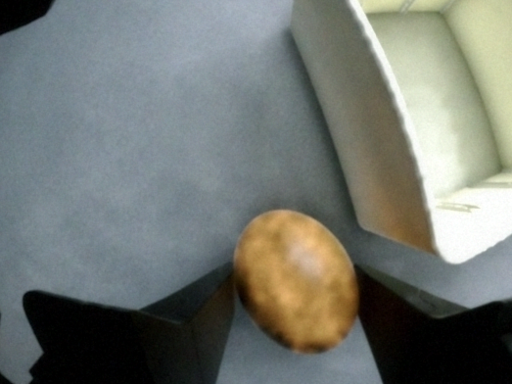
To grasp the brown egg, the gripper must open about 40 mm.
